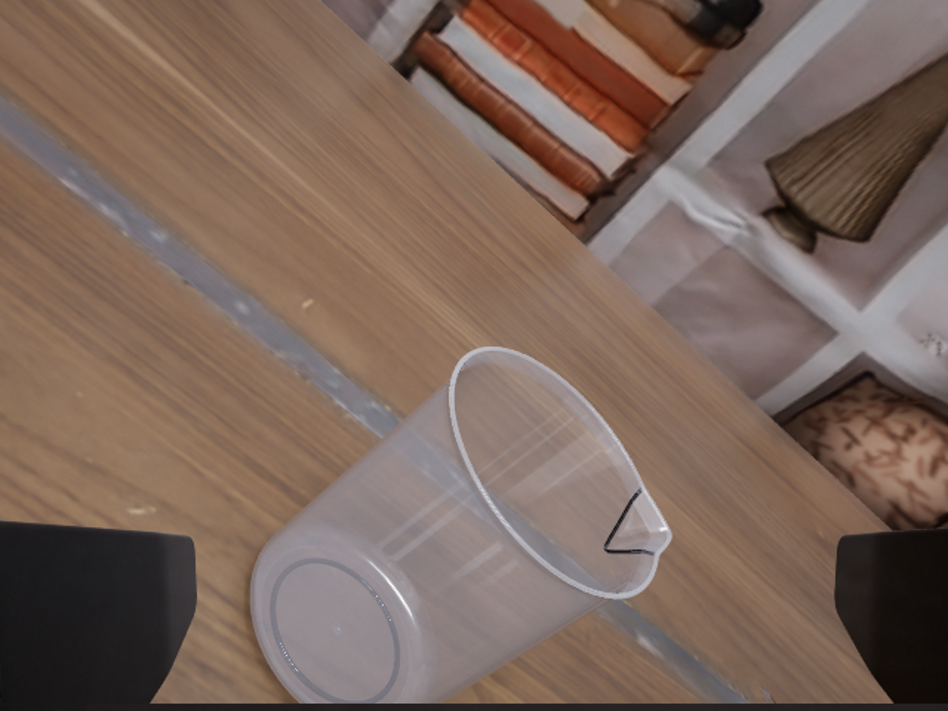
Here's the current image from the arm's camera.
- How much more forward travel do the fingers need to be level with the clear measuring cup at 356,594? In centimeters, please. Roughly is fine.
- 12 centimeters.
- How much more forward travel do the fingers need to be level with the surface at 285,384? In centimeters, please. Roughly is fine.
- 23 centimeters.
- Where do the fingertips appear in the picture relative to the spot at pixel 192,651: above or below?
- Above.
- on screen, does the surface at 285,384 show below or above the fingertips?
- Above.
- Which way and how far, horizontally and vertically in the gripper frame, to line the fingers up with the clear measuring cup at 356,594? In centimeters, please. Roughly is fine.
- Left by 4 centimeters; down by 5 centimeters.
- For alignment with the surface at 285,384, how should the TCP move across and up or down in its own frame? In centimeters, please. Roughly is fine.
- Left by 7 centimeters; down by 2 centimeters.
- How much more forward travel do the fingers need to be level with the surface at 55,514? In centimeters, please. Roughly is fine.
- 13 centimeters.
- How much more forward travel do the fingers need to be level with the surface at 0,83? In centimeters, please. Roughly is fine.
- 24 centimeters.
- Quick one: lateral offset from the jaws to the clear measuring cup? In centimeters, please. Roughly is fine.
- Left by 4 centimeters.
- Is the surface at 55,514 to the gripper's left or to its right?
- Left.
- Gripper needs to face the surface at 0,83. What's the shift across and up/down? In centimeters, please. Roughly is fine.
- Left by 17 centimeters; up by 8 centimeters.
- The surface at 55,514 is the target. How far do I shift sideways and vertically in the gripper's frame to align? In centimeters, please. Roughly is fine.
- Left by 11 centimeters; down by 3 centimeters.
